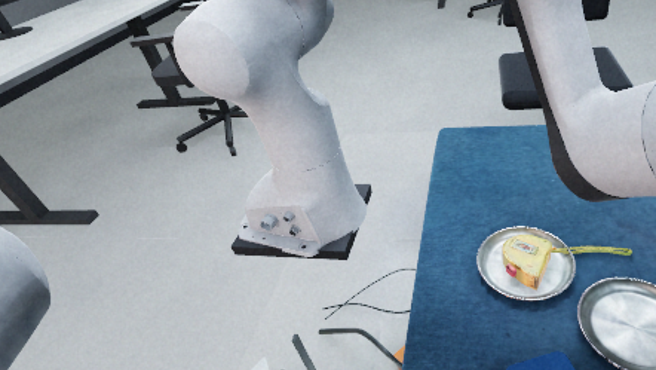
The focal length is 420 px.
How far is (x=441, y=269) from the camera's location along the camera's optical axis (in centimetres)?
61.1

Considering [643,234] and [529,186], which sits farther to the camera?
[529,186]

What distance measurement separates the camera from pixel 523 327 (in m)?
0.50

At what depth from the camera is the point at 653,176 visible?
272mm

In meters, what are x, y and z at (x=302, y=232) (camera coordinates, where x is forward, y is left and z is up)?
(0.701, 0.034, -0.077)

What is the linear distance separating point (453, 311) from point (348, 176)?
0.27 m

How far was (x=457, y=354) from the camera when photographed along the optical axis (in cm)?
50.3

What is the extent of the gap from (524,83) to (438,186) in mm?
845

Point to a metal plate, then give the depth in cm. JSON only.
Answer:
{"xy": [555, 271], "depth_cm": 54.7}

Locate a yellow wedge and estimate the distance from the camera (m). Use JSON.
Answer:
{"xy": [521, 250], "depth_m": 0.552}

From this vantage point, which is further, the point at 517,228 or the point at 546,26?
the point at 517,228

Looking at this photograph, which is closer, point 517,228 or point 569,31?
point 569,31

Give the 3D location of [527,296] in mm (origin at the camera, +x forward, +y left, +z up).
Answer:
(530, -275, -154)

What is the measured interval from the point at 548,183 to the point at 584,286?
8.96 inches

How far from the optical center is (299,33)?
53.3 cm

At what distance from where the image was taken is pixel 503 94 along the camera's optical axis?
1353 mm

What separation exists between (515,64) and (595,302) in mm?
1227

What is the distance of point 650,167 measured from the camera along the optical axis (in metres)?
0.27

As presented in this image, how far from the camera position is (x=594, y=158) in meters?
0.31
